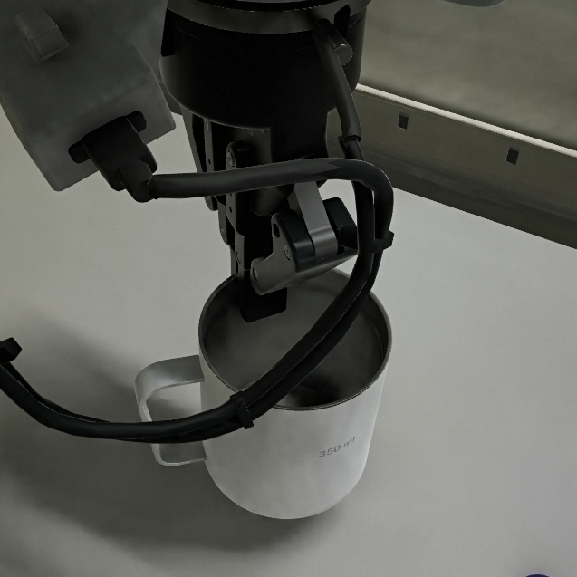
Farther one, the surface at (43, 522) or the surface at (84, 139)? surface at (43, 522)
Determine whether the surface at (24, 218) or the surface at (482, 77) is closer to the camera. surface at (24, 218)
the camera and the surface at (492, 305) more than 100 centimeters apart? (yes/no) no
